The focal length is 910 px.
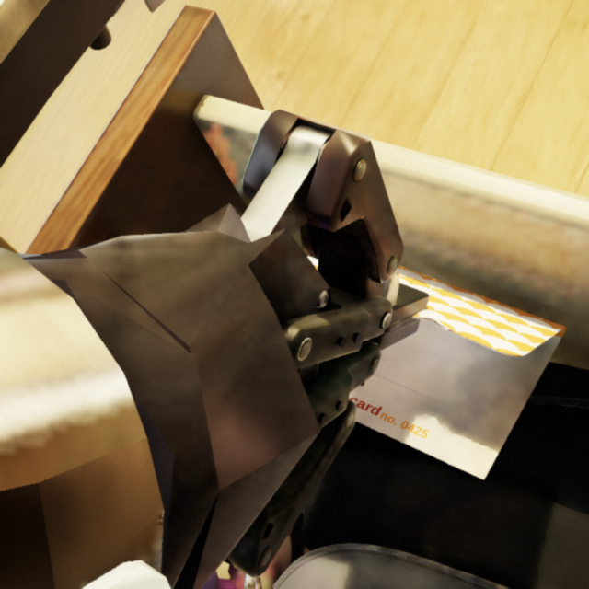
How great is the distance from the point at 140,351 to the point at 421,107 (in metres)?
1.427

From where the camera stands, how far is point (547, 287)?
1.131 ft

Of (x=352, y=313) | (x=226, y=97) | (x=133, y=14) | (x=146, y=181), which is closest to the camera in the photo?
(x=352, y=313)

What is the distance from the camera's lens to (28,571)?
11.1cm

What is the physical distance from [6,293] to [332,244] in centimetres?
13.8

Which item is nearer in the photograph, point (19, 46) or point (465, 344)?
point (465, 344)

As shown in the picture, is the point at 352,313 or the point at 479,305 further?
the point at 479,305

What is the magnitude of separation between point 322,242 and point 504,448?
0.144 m

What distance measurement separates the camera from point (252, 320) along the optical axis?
6.99 inches

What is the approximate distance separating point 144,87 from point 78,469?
9.82 inches

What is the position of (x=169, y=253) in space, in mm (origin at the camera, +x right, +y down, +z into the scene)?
(-25, -8, 180)

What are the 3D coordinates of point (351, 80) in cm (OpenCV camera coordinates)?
(9.9, -37.4, 158.8)

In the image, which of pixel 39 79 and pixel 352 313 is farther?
pixel 39 79

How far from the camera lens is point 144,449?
13.1 cm

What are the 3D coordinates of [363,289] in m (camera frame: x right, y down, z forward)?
(0.019, -0.001, 0.258)

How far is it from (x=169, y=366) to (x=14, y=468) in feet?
0.143

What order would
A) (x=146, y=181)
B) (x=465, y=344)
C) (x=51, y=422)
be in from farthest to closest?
(x=146, y=181), (x=465, y=344), (x=51, y=422)

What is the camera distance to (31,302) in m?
0.130

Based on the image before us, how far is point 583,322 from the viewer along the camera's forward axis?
0.357m

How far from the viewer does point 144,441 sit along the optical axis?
0.432 ft

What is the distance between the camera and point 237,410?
0.546ft

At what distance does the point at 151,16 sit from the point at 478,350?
162.6cm

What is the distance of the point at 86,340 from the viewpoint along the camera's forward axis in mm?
133
